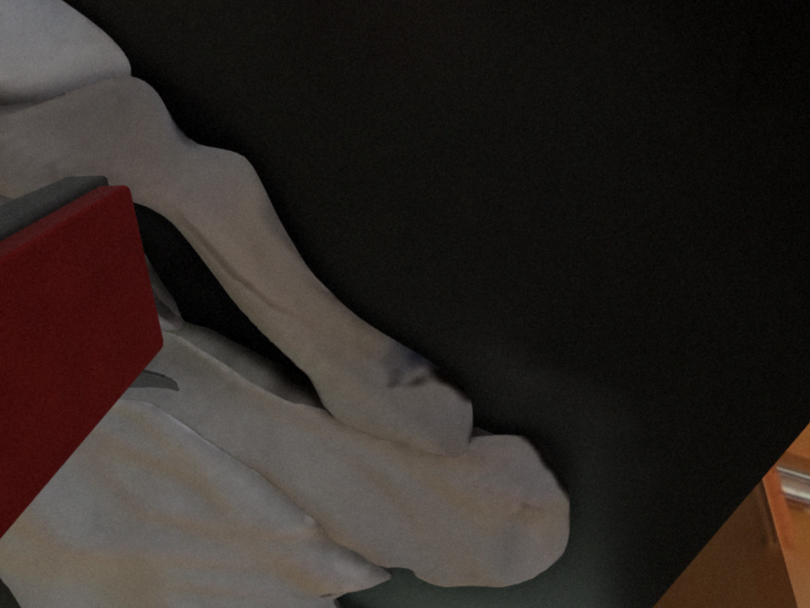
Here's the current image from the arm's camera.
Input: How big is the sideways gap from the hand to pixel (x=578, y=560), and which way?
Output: 2.3 centimetres right.
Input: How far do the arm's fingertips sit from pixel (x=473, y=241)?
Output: 4.2 centimetres.
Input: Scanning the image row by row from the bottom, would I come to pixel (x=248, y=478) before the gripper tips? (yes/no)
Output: Yes.
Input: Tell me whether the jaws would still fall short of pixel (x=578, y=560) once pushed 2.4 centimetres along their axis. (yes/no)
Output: Yes.
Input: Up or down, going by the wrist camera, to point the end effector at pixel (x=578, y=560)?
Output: Down.
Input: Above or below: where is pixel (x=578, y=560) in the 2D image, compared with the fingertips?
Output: Below.
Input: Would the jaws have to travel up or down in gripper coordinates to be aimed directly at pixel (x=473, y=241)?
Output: Down.
